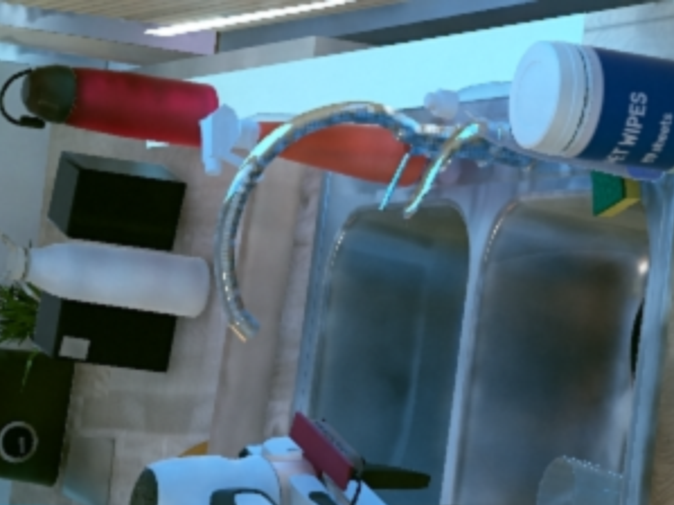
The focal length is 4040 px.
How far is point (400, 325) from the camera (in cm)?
458.0
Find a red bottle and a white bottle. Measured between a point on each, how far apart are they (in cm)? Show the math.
Red bottle: pixel (183, 102), depth ≈ 491.3 cm
White bottle: pixel (185, 291), depth ≈ 488.1 cm
Offset in the image plane ≈ 23.1 cm
Depth offset = 491.3 - 488.1 = 3.2 cm
Straight-line distance = sqrt(offset in the image plane^2 + depth offset^2) = sqrt(23.1^2 + 3.2^2) = 23.3 cm
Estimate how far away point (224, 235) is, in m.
4.105
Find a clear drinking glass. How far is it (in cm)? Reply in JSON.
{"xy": [578, 485], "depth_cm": 407.5}
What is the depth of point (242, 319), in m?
4.121
